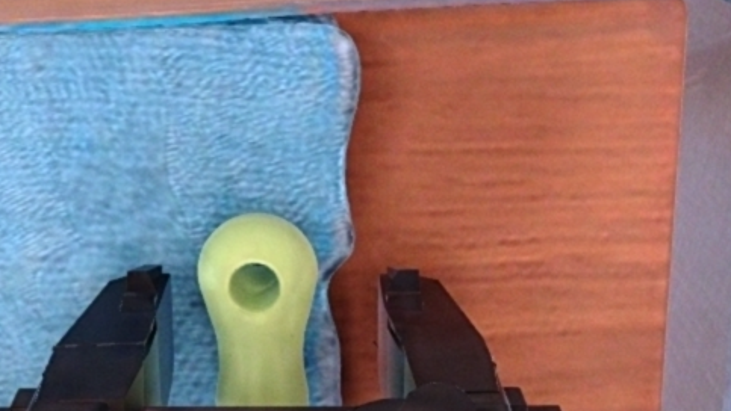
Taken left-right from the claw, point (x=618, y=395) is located 3.0 inches right.
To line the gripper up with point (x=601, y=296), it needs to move 2.8 inches right.
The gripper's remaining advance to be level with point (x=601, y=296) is 0.4 inches.
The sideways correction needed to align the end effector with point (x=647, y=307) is 3.2 inches right.
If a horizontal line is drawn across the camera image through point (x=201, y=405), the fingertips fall above it.
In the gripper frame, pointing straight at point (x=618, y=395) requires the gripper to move down.
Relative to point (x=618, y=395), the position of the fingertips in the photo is higher.
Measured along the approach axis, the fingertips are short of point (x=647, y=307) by 0.4 inches.
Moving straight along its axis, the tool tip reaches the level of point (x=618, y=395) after 0.5 inches.
